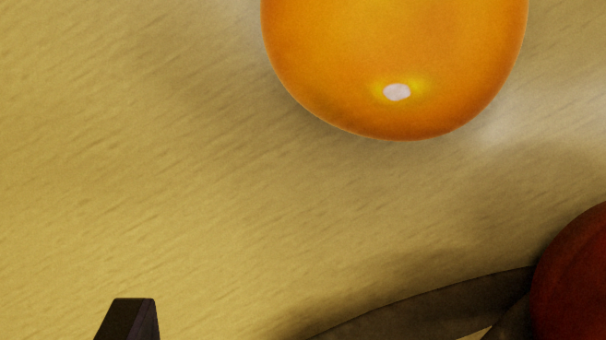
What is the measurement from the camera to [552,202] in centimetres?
23.2

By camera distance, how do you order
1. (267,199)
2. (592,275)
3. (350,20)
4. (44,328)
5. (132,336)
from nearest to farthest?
(132,336), (350,20), (592,275), (267,199), (44,328)

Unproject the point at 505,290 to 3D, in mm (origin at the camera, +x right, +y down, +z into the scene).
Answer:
(81, 48, 236)

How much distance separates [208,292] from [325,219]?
0.191 ft

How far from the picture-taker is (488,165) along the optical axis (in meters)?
0.23

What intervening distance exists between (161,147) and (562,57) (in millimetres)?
148

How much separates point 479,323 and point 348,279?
0.06 metres

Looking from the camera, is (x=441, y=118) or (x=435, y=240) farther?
(x=435, y=240)

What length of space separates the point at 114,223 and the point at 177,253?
2.7cm

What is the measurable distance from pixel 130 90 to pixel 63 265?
8.1 cm

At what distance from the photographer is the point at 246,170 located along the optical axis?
0.23 m

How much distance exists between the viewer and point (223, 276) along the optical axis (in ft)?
0.80

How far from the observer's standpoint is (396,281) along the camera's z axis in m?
0.24

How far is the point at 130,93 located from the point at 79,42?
24mm

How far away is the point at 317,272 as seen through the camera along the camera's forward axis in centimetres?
24.3

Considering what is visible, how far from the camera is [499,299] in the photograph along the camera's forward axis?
236 millimetres

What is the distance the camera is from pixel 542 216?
0.23 meters

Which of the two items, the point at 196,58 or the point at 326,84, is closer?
the point at 326,84

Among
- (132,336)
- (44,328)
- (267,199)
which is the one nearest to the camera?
(132,336)

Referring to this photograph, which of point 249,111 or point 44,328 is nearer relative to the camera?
point 249,111

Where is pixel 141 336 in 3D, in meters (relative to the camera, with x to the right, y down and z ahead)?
(-0.026, 0.027, 0.096)

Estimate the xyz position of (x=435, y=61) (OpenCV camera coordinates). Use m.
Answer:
(0.034, -0.028, 0.151)

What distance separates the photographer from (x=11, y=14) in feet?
0.67
